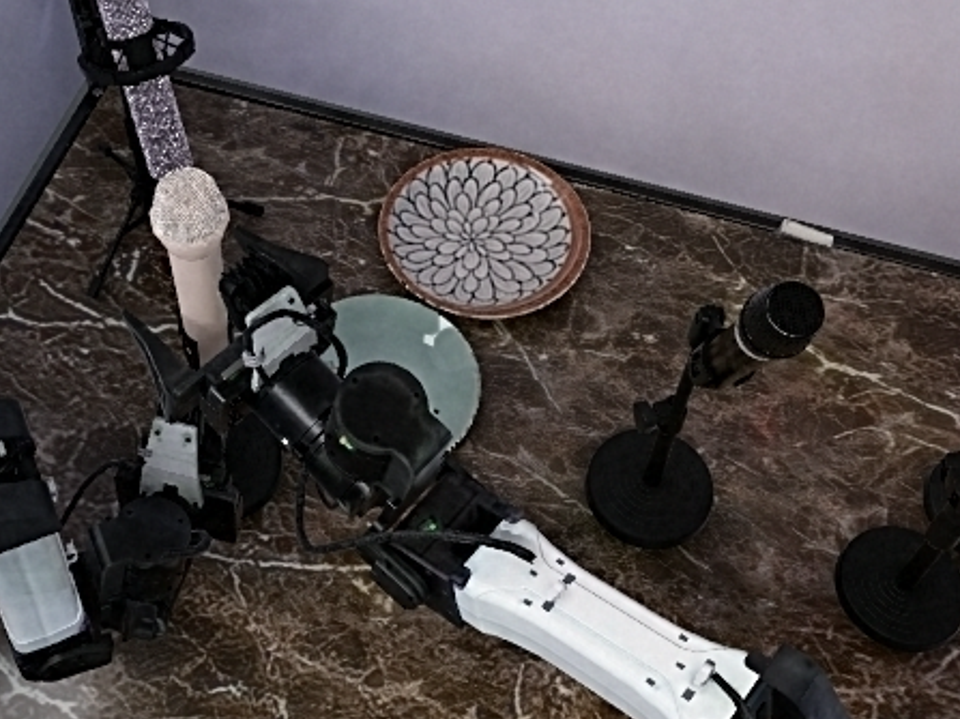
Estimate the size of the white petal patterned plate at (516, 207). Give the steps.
Physical span ~ 21.7 cm
Edge pixels: (377, 233), (590, 233)
Span in the image = 590 - 377 = 213 px
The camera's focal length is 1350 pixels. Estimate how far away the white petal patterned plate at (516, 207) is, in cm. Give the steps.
Distance = focal length * physical span / span in the image = 1350 * 21.7 / 213 = 137.5 cm
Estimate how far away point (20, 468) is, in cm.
87.0
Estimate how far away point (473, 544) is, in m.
0.83
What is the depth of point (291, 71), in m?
1.52
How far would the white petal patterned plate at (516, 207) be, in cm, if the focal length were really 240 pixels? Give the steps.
Distance = focal length * physical span / span in the image = 240 * 21.7 / 213 = 24.5 cm
